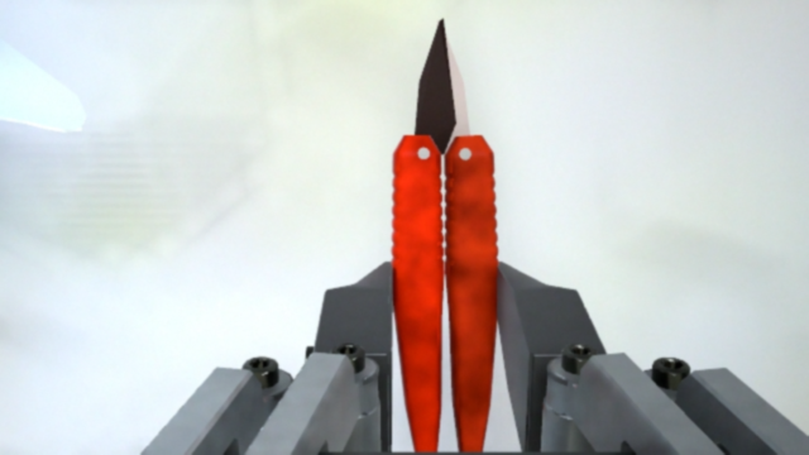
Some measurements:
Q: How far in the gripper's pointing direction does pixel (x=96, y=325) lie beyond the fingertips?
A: 52 mm.
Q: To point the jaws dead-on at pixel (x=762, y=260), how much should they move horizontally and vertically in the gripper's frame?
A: Right: 92 mm / down: 11 mm.
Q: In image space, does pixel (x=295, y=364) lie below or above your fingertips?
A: Below.
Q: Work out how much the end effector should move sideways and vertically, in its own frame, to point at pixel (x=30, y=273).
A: Left: 123 mm / down: 21 mm.
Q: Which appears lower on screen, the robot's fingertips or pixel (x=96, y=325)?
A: Pixel (x=96, y=325).
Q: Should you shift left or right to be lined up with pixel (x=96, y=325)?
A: Left.
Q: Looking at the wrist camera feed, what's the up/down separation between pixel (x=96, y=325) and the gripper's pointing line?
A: Down: 35 mm.
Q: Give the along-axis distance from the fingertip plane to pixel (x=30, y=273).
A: 59 mm.
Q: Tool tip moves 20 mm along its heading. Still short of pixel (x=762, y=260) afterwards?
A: Yep.
